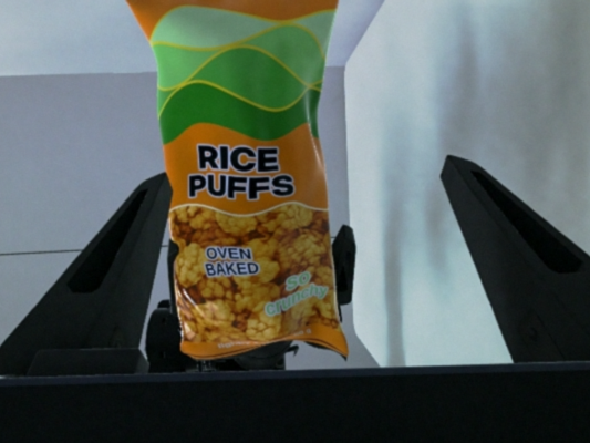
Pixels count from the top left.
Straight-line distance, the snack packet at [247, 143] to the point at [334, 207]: 0.714 m.
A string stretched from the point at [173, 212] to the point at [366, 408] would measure 0.152 m.
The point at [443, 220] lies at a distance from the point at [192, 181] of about 0.322 m.
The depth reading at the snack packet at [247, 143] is 0.162 m.
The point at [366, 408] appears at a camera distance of 0.049 m.
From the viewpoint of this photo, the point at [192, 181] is 0.170 m away.
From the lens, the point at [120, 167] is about 0.817 m away.
